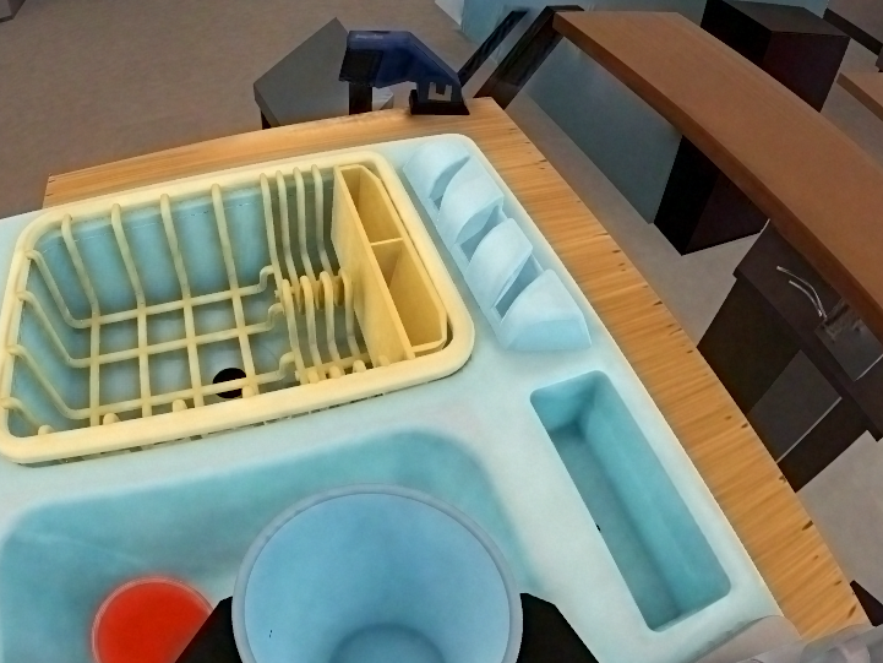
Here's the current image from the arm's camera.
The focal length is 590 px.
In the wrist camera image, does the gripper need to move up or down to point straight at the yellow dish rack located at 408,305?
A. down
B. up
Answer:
B
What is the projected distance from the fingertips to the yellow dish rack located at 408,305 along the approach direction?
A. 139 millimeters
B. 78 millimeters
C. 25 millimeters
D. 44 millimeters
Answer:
A
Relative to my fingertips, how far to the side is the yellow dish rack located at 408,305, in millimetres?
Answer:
9 millimeters to the right
